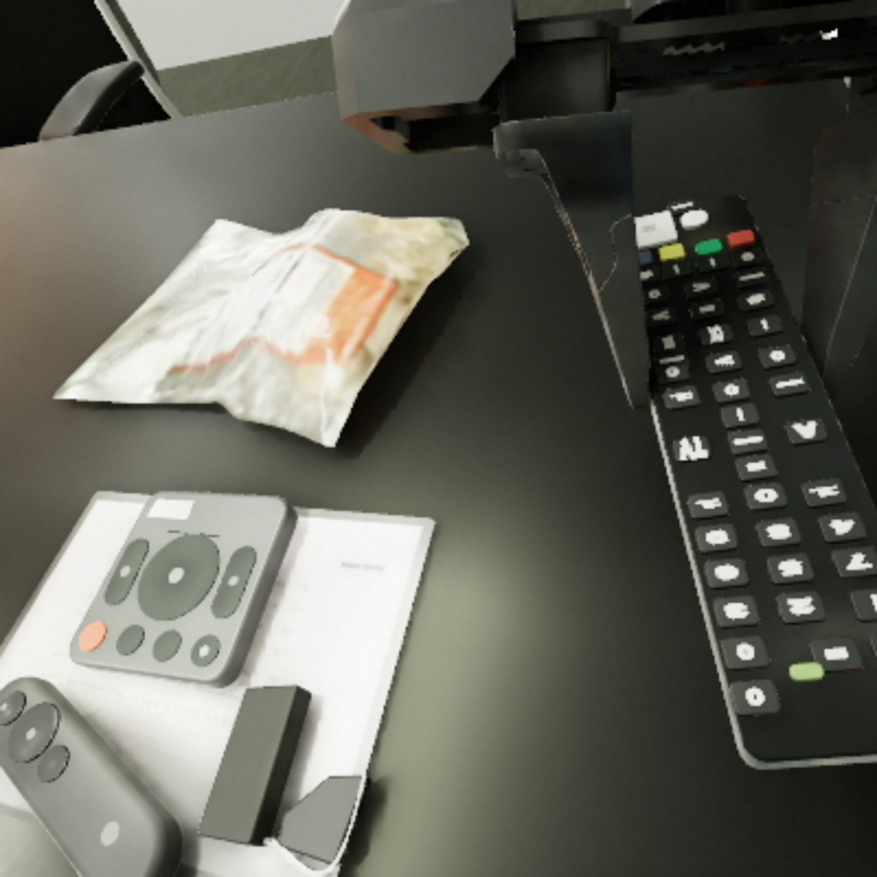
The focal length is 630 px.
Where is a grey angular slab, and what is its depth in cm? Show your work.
Location: (343, 801)
Edges: (303, 798), (352, 837)
Size in pixels = √((352 - 303)² + (837 - 798)²) = 63 px
Actual size ≈ 2.2 cm
Distance from the camera = focal length · actual size / size in pixels = 630 · 2.2 / 63 = 22.0 cm
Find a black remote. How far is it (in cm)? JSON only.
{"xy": [840, 674], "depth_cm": 12.3}
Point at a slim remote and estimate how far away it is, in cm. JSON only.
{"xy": [58, 750], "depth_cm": 24.0}
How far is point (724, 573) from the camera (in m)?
0.138
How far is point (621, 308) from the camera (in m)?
0.159
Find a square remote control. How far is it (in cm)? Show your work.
Location: (191, 573)
Edges: (148, 677), (217, 493)
Size in pixels = √((217 - 148)² + (677 - 493)²) = 197 px
Actual size ≈ 8.2 cm
Distance from the camera = focal length · actual size / size in pixels = 630 · 8.2 / 197 = 26.2 cm
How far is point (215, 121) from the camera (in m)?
0.566
